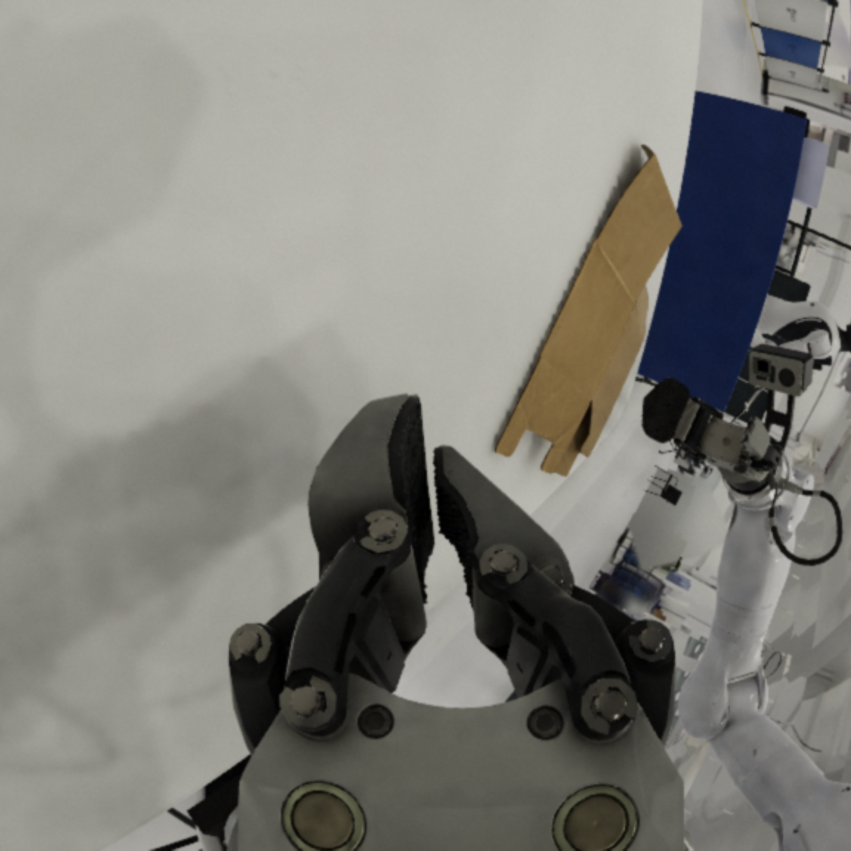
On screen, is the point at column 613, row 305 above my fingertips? yes
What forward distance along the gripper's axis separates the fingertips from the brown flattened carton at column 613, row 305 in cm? 16.8
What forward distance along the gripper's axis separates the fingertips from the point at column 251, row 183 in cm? 0.9
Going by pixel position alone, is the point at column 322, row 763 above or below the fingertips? below
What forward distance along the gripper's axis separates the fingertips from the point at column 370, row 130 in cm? 3.8
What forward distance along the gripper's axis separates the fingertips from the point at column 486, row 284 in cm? 8.0
